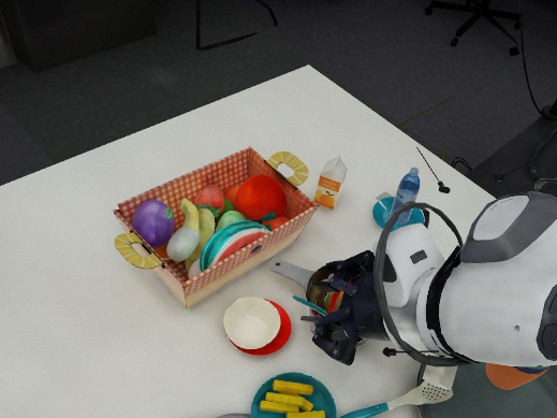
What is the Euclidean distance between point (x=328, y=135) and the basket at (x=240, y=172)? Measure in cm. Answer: 27.6
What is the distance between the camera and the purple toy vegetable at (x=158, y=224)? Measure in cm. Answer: 77.2
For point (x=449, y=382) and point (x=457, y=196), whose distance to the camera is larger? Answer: point (x=457, y=196)
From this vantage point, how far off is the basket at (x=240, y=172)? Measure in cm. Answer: 93.2
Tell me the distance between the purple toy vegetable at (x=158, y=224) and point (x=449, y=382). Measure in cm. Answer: 45.2
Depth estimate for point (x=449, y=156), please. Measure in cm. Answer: 237.7
